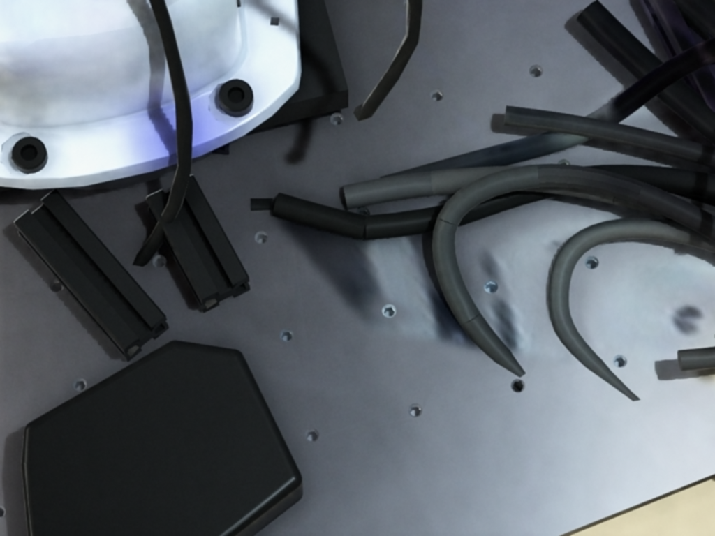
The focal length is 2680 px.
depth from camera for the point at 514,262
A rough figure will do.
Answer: 41 inches
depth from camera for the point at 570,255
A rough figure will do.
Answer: 40 inches
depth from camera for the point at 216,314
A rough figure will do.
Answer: 40 inches
